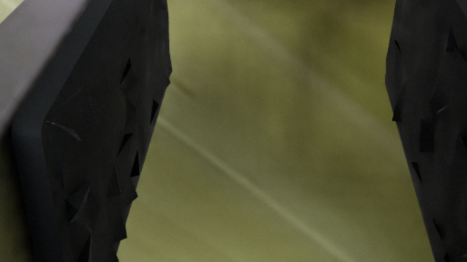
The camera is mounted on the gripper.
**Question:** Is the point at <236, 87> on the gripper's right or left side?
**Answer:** left

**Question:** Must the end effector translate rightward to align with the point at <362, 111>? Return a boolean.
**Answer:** True

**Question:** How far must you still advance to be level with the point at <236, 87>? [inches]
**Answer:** 3.4

